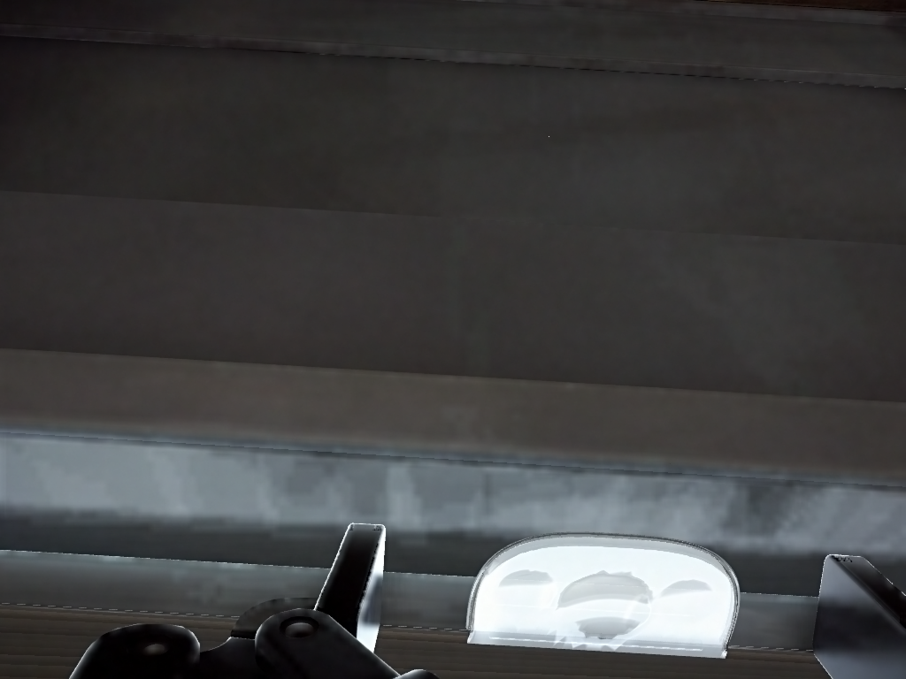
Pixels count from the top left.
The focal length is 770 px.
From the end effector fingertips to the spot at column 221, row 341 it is 14.5cm.
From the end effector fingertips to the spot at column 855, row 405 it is 7.6cm.
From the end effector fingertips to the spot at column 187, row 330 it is 15.7cm.
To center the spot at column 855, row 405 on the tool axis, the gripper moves 6.7cm right and 2.8cm up.
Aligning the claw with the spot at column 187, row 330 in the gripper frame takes 12.0cm left and 3.4cm up.
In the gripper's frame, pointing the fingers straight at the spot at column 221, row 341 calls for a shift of 10.7cm left and 3.1cm up.
